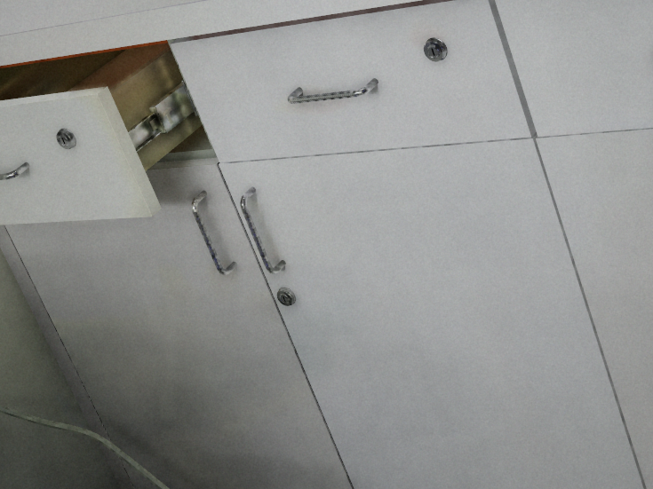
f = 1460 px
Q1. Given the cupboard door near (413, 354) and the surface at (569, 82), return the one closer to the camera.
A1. the surface at (569, 82)

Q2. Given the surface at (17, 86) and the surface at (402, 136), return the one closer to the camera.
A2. the surface at (402, 136)

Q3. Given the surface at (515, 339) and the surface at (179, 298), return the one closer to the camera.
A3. the surface at (515, 339)

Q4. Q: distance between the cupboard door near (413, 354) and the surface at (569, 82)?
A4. 0.45 metres

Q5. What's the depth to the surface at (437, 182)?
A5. 1.56 metres

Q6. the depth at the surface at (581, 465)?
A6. 1.68 metres

